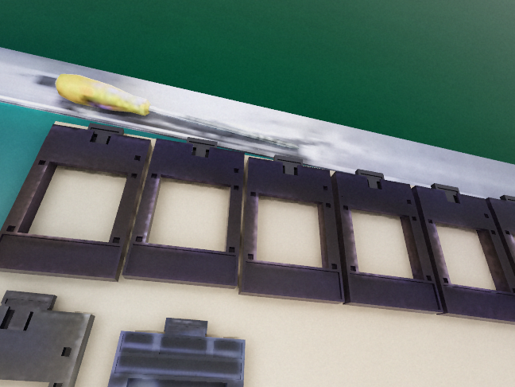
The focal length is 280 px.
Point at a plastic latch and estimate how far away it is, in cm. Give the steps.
Pixel: (180, 325)
Edge pixels: (164, 325), (207, 328)
Span in the image = √((207 - 164)² + (328 - 325)²) = 43 px
Actual span ≈ 1.8 cm
Depth = focal length × actual span / span in the image = 280 × 1.8 / 43 = 11.7 cm
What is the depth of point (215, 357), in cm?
11.5
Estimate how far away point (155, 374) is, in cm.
11.0
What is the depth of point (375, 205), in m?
0.168
